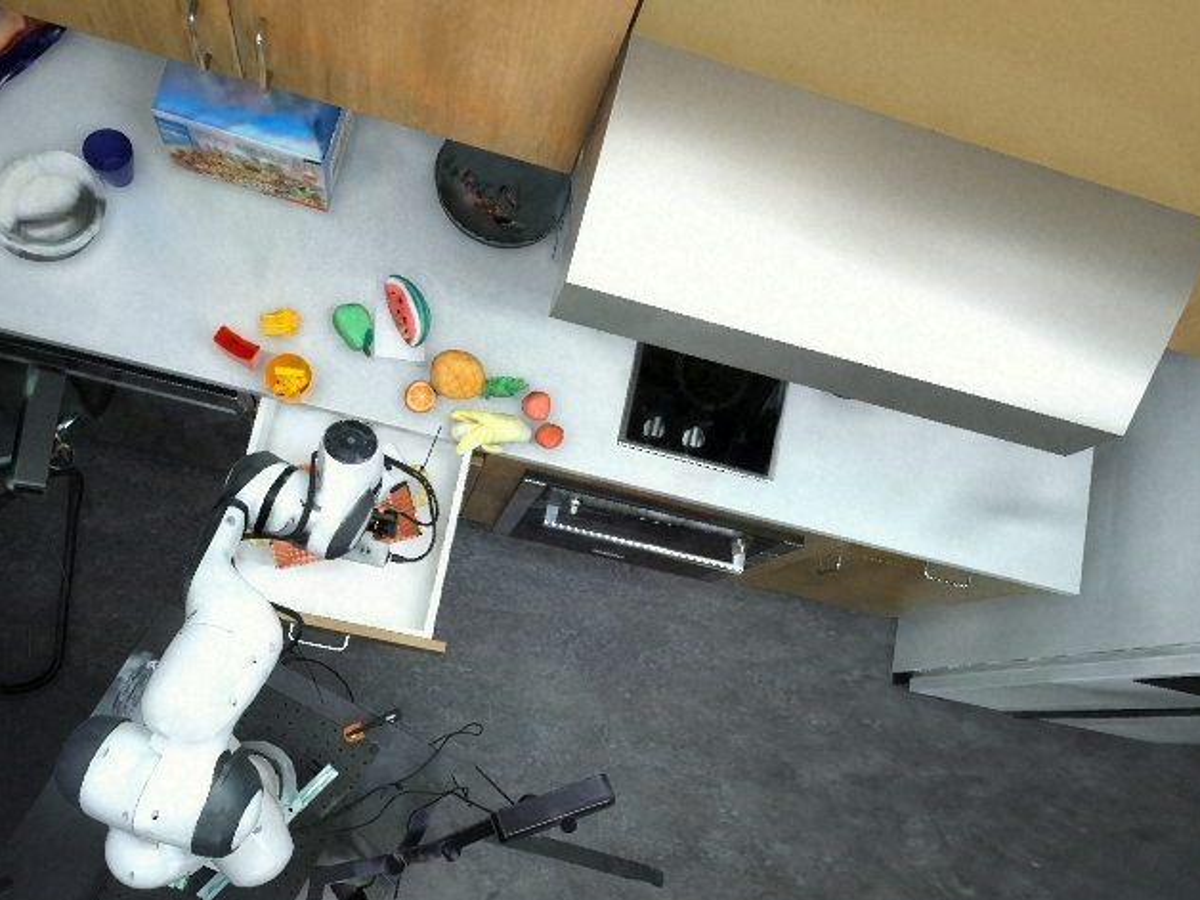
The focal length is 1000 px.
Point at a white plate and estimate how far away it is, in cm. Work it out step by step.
Pixel: (52, 218)
Edges: (9, 163), (87, 241)
Size in pixels = √((87 - 9)² + (241 - 163)²) = 110 px
Actual size ≈ 18.2 cm
Depth = focal length · actual size / size in pixels = 1000 · 18.2 / 110 = 165.5 cm
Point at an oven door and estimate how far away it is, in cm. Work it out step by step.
Pixel: (593, 534)
Edges: (502, 508), (746, 569)
Size in pixels = √((746 - 502)² + (569 - 508)²) = 252 px
Actual size ≈ 56.1 cm
Depth = focal length · actual size / size in pixels = 1000 · 56.1 / 252 = 222.6 cm
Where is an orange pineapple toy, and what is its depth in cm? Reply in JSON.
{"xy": [461, 377], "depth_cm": 174.6}
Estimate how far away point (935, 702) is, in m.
2.865
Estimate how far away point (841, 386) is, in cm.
131.5
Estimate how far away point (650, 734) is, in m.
2.687
